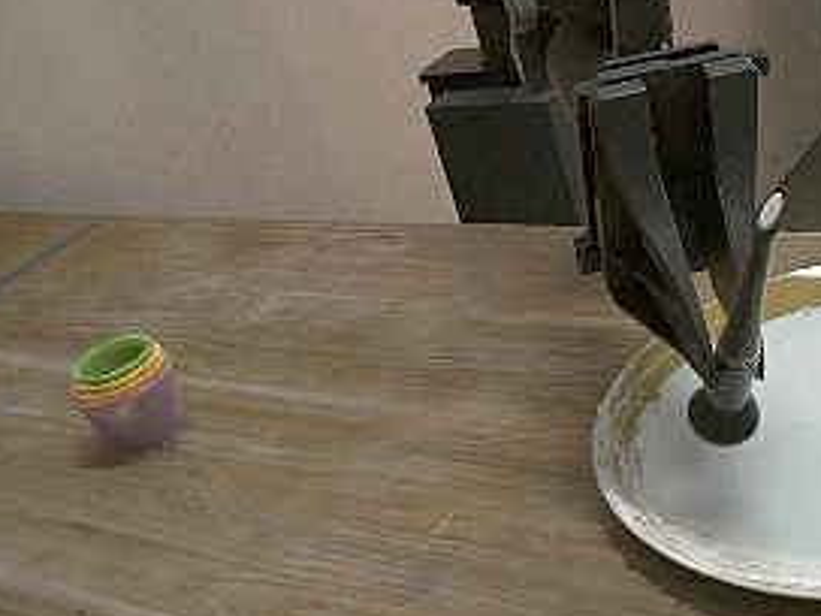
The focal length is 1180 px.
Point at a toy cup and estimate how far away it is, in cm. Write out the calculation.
Pixel: (104, 369)
Endpoints: (72, 380), (153, 339)
Apparent span = √((153 − 72)² + (380 − 339)²) = 91 px
Actual span ≈ 5.0 cm
Depth = focal length × actual span ÷ apparent span = 1180 × 5.0 ÷ 91 = 64.8 cm
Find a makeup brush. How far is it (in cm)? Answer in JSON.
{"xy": [710, 412], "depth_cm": 48.8}
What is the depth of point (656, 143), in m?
0.485
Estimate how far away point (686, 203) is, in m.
0.506
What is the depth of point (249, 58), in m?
1.492
